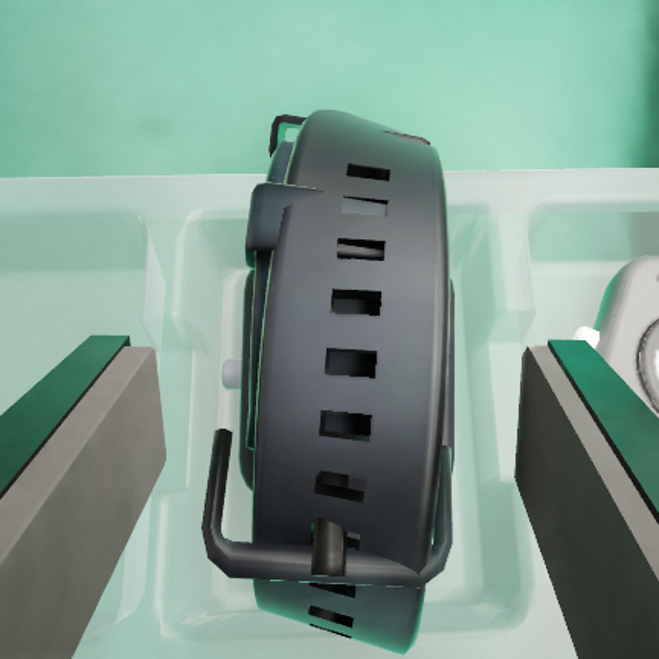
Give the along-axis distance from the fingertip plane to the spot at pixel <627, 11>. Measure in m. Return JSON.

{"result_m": 0.107}

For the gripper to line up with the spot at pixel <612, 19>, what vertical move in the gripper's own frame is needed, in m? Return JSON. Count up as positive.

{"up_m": 0.043}

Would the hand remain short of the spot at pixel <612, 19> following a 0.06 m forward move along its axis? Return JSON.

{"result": true}

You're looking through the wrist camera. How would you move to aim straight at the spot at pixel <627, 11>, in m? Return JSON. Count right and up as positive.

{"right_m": 0.063, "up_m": 0.044}

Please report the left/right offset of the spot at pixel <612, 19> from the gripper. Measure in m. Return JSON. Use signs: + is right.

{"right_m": 0.059}

